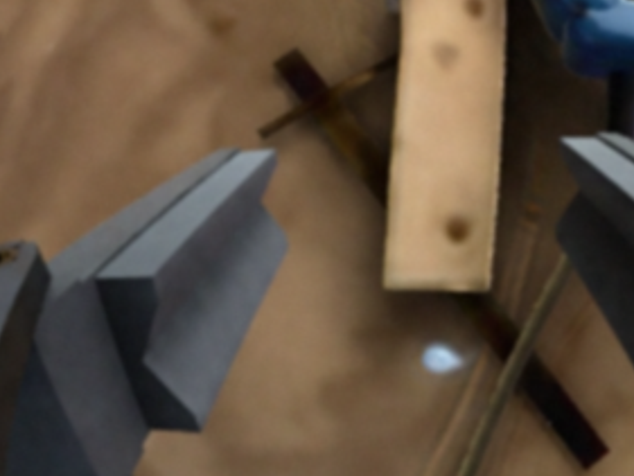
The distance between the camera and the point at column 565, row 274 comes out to 6 inches.
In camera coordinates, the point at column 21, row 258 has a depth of 2 inches.
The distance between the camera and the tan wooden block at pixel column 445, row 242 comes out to 6 inches.
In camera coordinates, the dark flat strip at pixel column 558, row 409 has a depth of 6 inches.
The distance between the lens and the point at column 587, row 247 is 3 inches.
